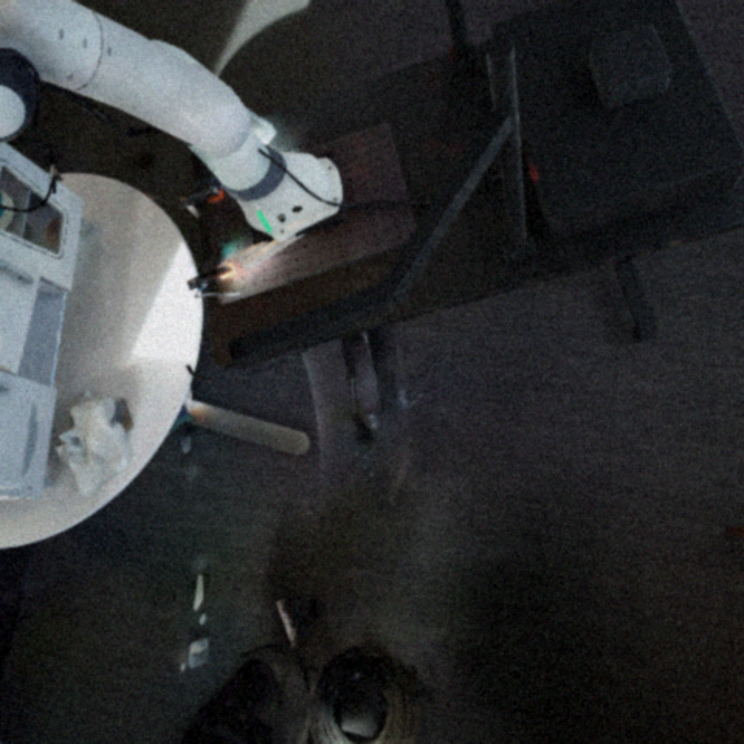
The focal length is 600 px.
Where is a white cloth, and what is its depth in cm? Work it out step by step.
Location: (93, 459)
Opposite edges: (86, 392), (101, 484)
Size in pixels = √((101 − 86)² + (484 − 392)²) = 93 px
Physical size ≈ 23.0 cm
Distance = focal length × physical size / size in pixels = 600 × 23.0 / 93 = 148.4 cm
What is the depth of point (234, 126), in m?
0.954
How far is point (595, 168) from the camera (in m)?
1.130
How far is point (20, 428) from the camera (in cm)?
130.2
